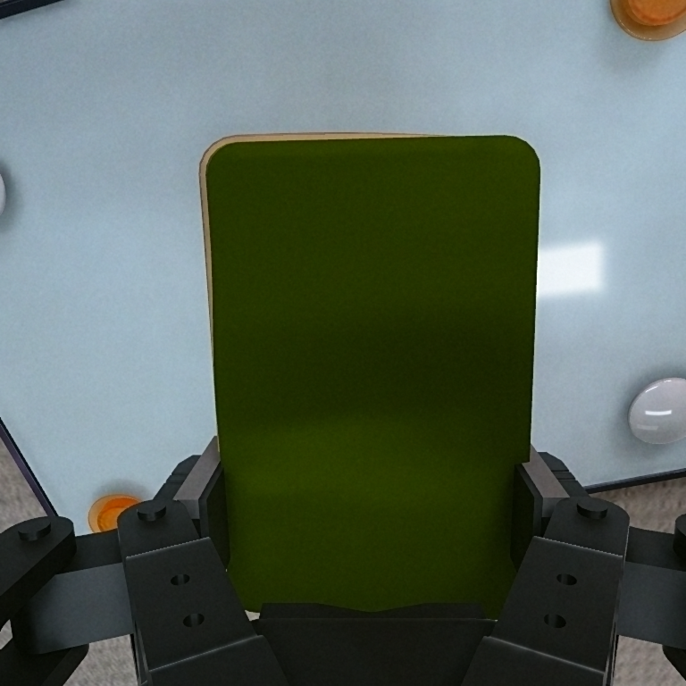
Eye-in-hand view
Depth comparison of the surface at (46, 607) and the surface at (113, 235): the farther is the surface at (113, 235).
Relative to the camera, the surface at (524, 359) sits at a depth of 4.8 inches.
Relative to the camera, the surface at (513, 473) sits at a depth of 5.0 inches.
